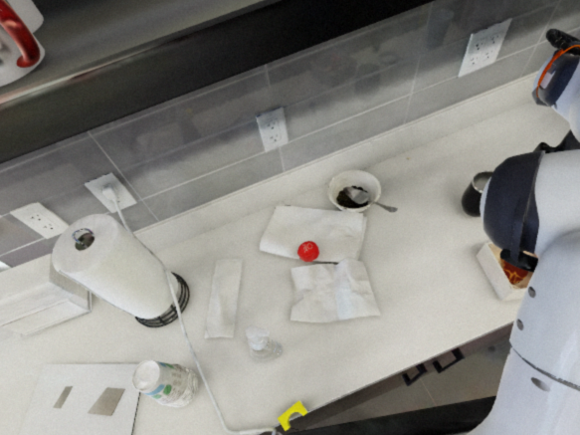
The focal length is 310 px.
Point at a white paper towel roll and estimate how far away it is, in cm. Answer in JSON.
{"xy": [126, 266], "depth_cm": 67.0}
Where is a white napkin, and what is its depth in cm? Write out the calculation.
Pixel: (333, 232)
Edge pixels: (265, 228), (362, 239)
Apparent size = √((362 − 265)² + (239 − 228)²) = 98 px
True size ≈ 28.5 cm
Depth = focal length × true size ÷ apparent size = 310 × 28.5 ÷ 98 = 90.2 cm
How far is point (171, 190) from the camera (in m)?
0.858
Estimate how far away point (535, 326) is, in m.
0.256
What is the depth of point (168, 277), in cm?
80.4
